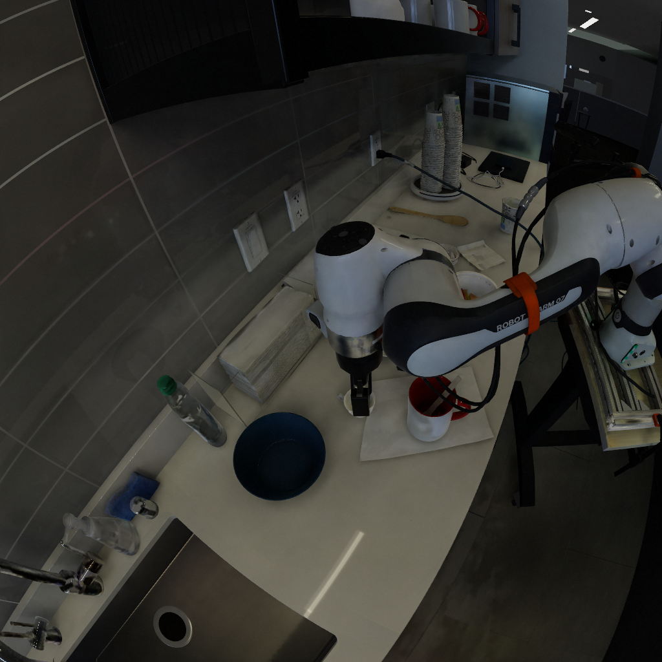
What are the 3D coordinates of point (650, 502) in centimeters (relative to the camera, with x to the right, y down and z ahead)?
(164.8, 88.5, 97.9)

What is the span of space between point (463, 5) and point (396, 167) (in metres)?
0.739

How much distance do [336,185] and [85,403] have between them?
0.813 meters

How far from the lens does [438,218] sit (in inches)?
44.14

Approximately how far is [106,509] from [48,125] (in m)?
0.677

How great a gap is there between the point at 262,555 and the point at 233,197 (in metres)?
0.679

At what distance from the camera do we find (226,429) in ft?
2.256

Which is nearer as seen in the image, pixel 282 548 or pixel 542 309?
pixel 542 309

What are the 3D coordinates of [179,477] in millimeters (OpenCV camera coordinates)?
(-326, 315, 619)

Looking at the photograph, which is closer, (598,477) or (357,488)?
(357,488)

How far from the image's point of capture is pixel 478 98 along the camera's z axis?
140.9cm

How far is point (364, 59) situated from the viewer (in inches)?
9.78

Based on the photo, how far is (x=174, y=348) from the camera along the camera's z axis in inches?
23.55

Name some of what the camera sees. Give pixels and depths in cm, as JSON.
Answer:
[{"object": "blue cloth", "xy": [121, 506], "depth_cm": 52.2}, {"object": "dark blue bowl", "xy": [292, 465], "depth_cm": 62.0}, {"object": "cabinet door", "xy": [503, 11], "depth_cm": 66.4}, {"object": "folded paper towels", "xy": [239, 353], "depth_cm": 66.1}, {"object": "soap dispenser", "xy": [103, 528], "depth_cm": 44.8}]

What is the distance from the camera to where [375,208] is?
1114mm

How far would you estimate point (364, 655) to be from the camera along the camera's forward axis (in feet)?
1.204

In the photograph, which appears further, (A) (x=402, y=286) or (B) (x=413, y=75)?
(B) (x=413, y=75)

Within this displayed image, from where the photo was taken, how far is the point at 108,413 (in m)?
0.497
